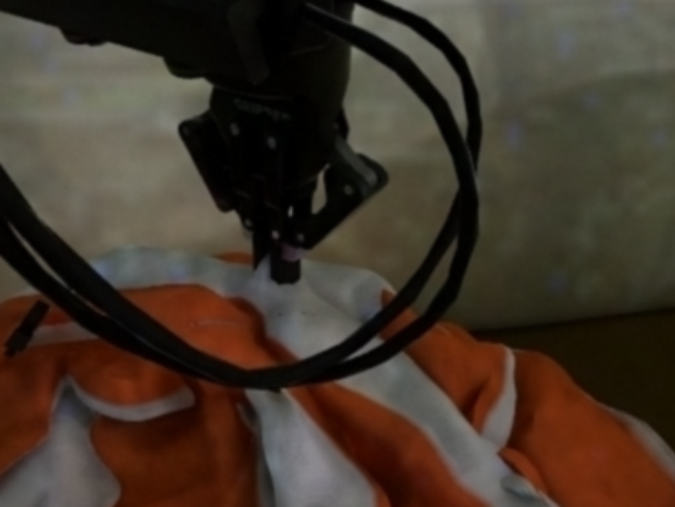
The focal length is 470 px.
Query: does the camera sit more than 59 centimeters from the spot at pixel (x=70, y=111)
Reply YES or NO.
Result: NO
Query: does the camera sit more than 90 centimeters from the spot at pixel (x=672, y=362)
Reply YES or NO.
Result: NO
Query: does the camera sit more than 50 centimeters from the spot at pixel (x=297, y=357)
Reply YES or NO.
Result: NO
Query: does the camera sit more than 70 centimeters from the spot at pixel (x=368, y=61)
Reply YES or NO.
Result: NO
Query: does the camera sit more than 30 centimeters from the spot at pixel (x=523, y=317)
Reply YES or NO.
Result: YES
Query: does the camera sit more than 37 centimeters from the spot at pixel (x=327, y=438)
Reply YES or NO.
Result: NO
